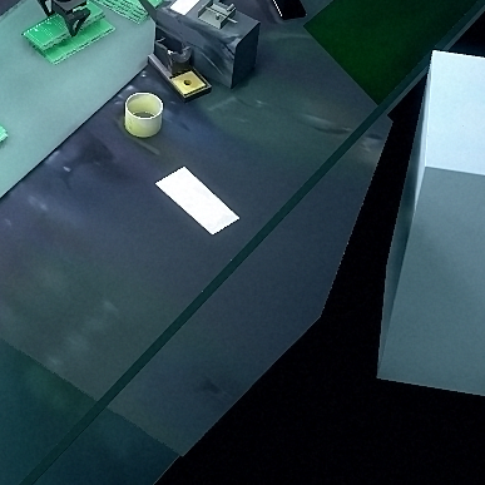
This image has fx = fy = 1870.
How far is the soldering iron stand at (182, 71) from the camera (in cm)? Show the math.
Physical size ≈ 17.1 cm
Edge pixels: (155, 40), (204, 95)
Size in pixels = √((204 − 155)² + (95 − 40)²) = 74 px
Depth = focal length × physical size ÷ size in pixels = 1870 × 17.1 ÷ 74 = 432.1 cm
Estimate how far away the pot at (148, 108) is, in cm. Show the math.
Physical size ≈ 10.1 cm
Edge pixels: (144, 93), (144, 136)
Size in pixels = 136 − 93 = 43 px
Depth = focal length × physical size ÷ size in pixels = 1870 × 10.1 ÷ 43 = 439.2 cm
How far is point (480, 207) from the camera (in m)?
4.161
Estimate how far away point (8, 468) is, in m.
3.547
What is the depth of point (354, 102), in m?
4.283
